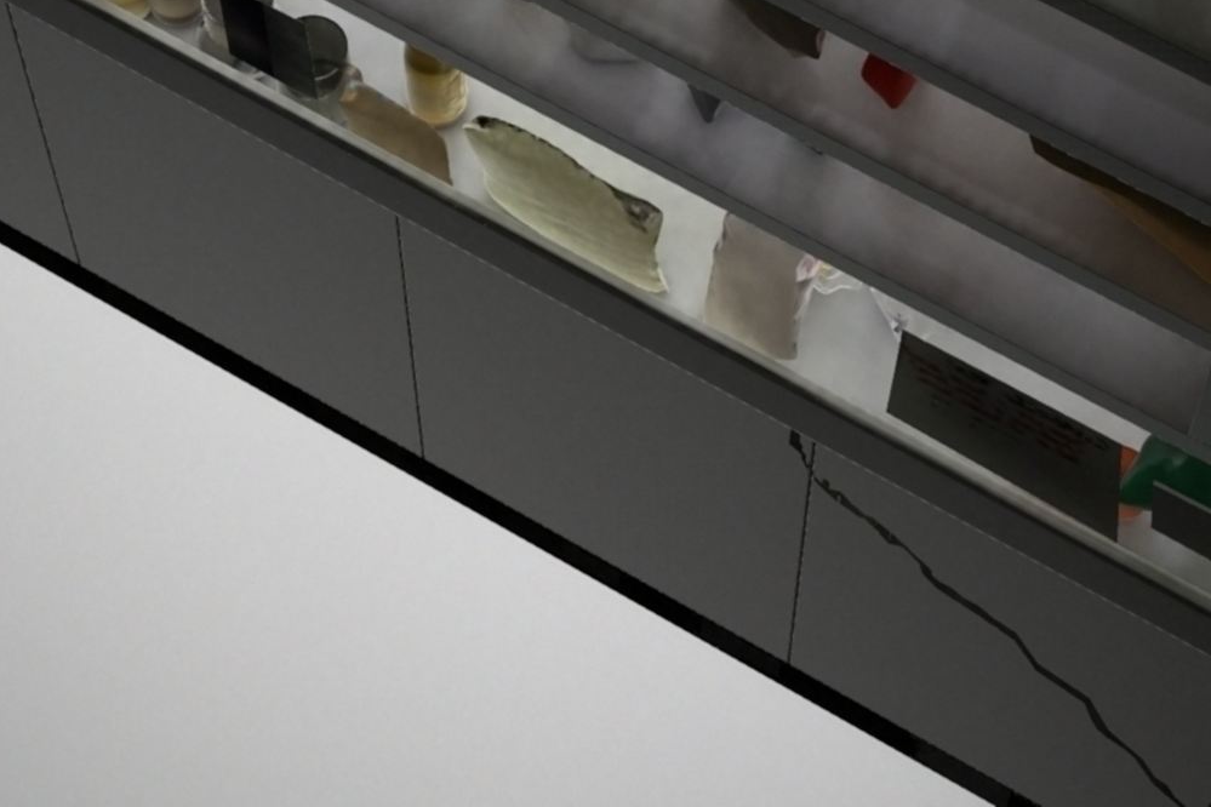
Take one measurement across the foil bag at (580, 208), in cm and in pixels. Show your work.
Real size ≈ 26.4 cm
Endpoints: (468, 142), (655, 253)
Apparent size = √((655 − 468)² + (253 − 142)²) = 217 px
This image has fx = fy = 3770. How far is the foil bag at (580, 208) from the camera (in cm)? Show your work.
Depth = focal length × real size / apparent size = 3770 × 26.4 / 217 = 458.7 cm
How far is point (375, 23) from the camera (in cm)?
428.2
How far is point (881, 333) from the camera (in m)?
4.583
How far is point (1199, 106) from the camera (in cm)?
361.2
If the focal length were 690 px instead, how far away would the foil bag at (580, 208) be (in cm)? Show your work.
Depth = focal length × real size / apparent size = 690 × 26.4 / 217 = 83.9 cm
